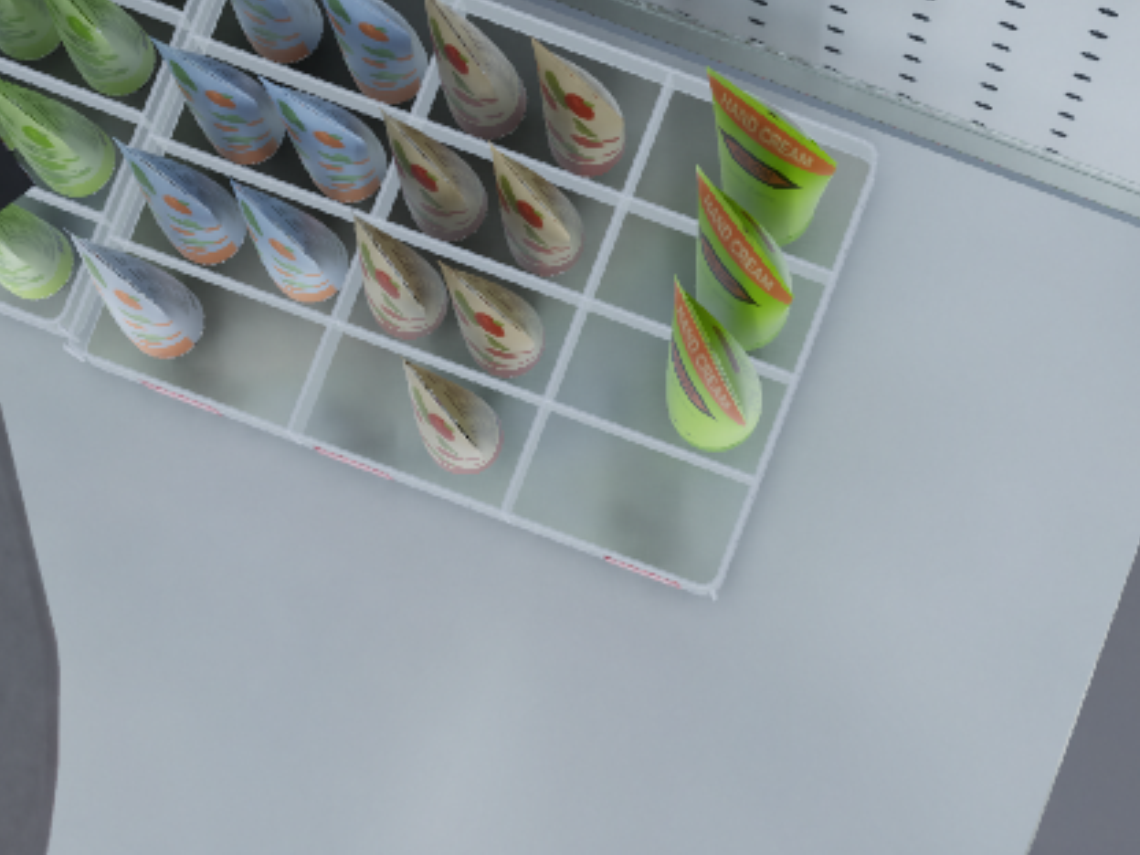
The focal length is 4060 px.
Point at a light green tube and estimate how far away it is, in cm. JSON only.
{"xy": [45, 143], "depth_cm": 118.7}
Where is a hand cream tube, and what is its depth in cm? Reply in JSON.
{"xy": [730, 275], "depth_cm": 115.0}
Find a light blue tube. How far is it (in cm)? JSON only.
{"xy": [231, 116], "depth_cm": 119.8}
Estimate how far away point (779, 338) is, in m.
1.27
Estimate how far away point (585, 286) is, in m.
1.28
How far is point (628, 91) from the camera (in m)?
1.28
